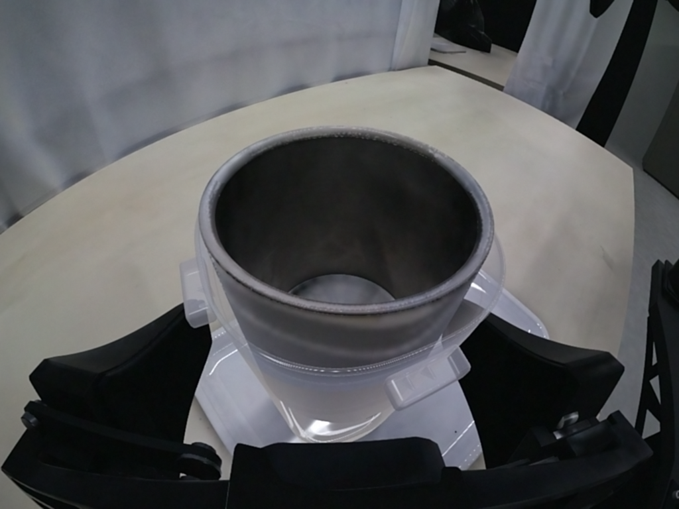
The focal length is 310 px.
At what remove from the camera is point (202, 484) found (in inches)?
1.27

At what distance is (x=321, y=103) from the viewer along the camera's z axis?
1.820ft

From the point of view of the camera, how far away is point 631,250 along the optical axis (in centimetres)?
33.6

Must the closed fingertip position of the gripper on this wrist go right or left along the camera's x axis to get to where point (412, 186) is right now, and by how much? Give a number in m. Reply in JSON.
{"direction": "right", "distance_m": 0.029}

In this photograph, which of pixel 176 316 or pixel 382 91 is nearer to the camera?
pixel 176 316

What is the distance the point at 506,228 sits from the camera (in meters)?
0.34

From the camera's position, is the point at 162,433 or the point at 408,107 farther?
the point at 408,107

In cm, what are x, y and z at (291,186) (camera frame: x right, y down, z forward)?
(-1.6, -2.3, 10.3)

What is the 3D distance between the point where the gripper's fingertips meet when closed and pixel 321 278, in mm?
23

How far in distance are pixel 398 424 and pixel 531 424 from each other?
152mm

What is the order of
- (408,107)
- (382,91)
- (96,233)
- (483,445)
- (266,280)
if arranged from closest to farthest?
(483,445) < (266,280) < (96,233) < (408,107) < (382,91)

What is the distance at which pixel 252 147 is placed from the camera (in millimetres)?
84

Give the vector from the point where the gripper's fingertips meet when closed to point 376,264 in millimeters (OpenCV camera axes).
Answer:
(21, -23, 9)

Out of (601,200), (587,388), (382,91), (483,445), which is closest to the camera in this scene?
(587,388)

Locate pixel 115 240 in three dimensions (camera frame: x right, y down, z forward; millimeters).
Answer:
(-258, -16, 297)

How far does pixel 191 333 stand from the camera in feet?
0.33

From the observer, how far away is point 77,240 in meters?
0.29

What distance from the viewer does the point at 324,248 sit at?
0.420 ft

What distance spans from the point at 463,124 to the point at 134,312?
60.1 centimetres

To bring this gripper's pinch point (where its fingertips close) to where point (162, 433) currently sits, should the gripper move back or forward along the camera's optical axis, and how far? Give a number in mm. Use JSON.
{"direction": "back", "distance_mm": 51}

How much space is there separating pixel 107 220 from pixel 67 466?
14.59 inches

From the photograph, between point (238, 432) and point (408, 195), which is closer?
point (408, 195)

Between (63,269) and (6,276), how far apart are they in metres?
0.12

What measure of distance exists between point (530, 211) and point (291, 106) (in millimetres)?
448

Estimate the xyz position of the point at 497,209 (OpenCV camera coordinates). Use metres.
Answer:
(0.203, -0.058, 0.365)

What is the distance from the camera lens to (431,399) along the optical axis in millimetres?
207

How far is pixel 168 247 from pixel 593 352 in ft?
1.12
